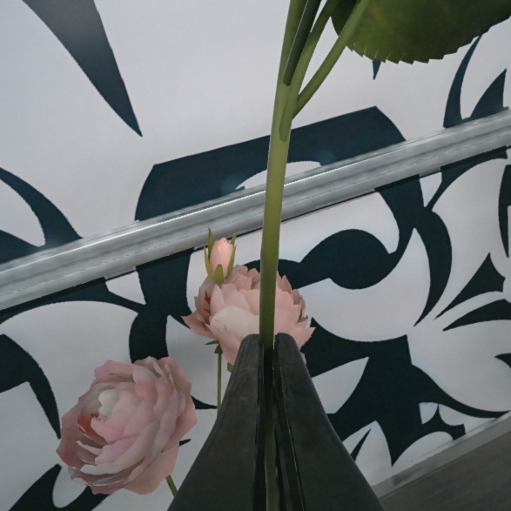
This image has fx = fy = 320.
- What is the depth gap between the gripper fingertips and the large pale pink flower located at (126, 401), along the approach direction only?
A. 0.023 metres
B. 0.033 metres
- B
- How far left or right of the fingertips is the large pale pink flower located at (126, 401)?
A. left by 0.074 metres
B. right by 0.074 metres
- A
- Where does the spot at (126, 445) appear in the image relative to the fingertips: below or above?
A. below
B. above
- A
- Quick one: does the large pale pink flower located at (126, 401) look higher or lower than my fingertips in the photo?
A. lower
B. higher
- A
